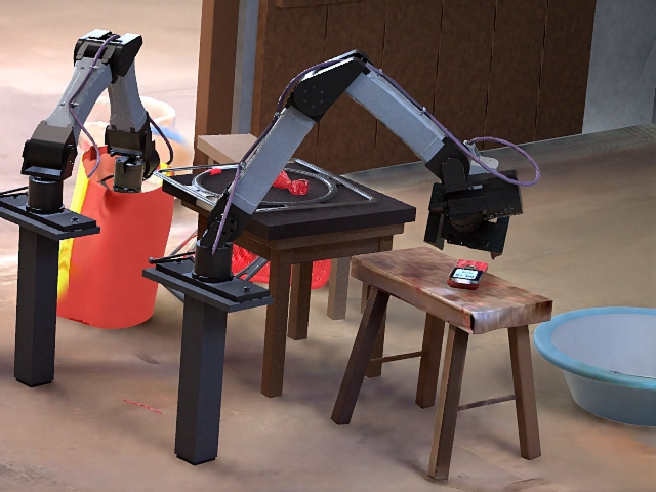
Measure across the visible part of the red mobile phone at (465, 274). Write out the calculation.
Actual size ≈ 5.8 cm
Opposite edges: (450, 272), (483, 277)
Apparent size = √((483 − 450)² + (277 − 272)²) = 33 px
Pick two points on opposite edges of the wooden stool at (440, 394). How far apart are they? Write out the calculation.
Actual size ≈ 32.2 cm
Opposite edges: (430, 477), (455, 288)
Apparent size = √((455 − 430)² + (477 − 288)²) = 191 px
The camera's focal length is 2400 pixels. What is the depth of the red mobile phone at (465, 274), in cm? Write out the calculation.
Depth = focal length × actual size / apparent size = 2400 × 5.8 / 33 = 421.8 cm
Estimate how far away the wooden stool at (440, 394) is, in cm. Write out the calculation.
Depth = focal length × actual size / apparent size = 2400 × 32.2 / 191 = 404.6 cm
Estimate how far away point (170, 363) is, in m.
4.552
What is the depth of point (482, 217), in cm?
399.2
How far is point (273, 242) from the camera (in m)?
4.287
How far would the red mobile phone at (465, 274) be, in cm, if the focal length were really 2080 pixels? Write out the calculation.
Depth = focal length × actual size / apparent size = 2080 × 5.8 / 33 = 365.6 cm
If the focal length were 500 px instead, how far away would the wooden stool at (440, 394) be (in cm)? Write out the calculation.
Depth = focal length × actual size / apparent size = 500 × 32.2 / 191 = 84.3 cm
